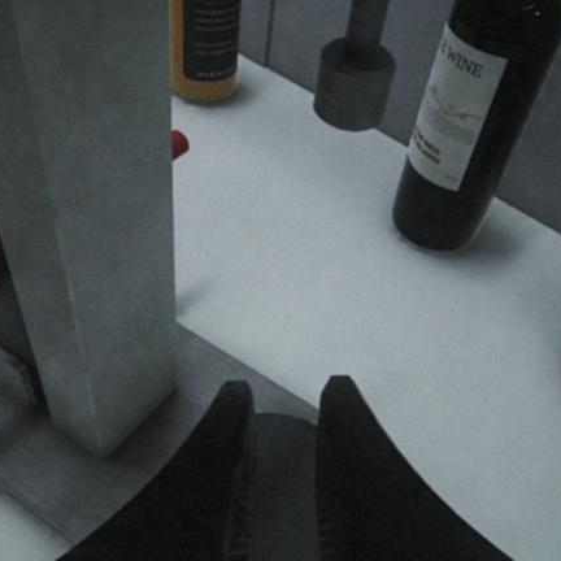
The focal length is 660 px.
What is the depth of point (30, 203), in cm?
18.7
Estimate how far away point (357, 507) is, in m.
0.077
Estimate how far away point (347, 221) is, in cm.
44.3
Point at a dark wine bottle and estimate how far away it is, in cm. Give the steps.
Pixel: (461, 182)
Edges: (422, 102), (523, 132)
Size in the image = sqrt((523 - 422)^2 + (132 - 102)^2) = 105 px
Physical size: about 6.0 cm
Depth = focal length * physical size / size in the image = 660 * 6.0 / 105 = 37.7 cm
